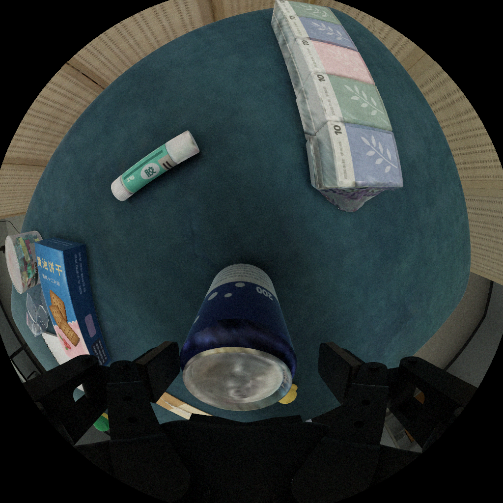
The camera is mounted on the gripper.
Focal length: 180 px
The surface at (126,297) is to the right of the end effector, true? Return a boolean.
False
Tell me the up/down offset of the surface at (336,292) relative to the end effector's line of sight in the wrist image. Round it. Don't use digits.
Three centimetres up.
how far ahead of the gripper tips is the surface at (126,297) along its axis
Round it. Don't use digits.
Nine centimetres.
